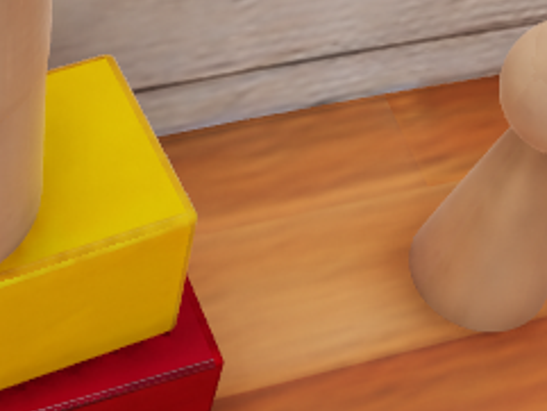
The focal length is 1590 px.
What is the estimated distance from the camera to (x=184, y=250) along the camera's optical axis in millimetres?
201

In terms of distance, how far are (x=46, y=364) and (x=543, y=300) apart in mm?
93

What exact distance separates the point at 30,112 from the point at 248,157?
108 mm

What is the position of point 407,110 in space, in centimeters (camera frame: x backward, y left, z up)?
(-28.7, -2.4, 1.7)

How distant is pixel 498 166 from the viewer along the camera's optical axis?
0.790 ft

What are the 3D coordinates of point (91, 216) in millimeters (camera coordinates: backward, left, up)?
(-193, 22, -1)

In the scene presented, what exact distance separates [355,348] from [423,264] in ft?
0.060

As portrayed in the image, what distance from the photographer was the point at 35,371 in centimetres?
20.9

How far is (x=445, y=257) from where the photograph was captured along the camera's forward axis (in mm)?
256

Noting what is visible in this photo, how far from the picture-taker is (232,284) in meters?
0.260

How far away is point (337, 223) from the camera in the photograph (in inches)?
10.64

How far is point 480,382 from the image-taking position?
257mm

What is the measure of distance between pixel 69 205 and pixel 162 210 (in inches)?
0.45

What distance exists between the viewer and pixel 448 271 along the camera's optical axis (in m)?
0.257

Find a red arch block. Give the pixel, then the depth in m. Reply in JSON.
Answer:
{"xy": [164, 375], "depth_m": 0.215}
